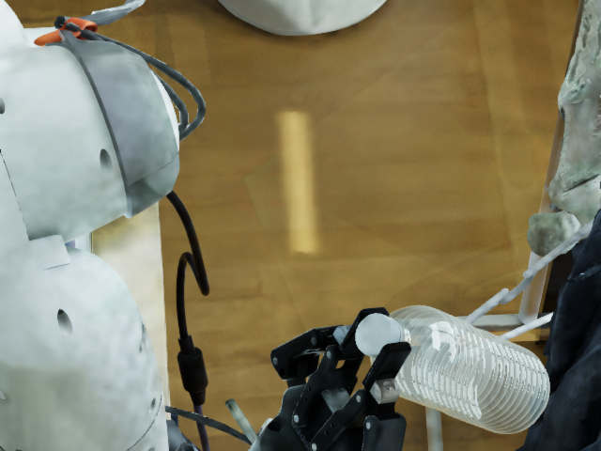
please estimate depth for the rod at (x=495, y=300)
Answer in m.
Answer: 1.77 m.
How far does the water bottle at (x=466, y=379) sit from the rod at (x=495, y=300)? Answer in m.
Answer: 0.42 m.
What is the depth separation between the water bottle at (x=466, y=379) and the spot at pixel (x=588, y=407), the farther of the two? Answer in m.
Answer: 0.34 m.
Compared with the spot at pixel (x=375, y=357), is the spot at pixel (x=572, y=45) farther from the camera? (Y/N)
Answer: Y.
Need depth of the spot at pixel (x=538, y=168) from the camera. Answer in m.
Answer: 2.85 m.
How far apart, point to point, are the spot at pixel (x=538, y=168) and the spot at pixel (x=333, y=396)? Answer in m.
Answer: 1.53 m.
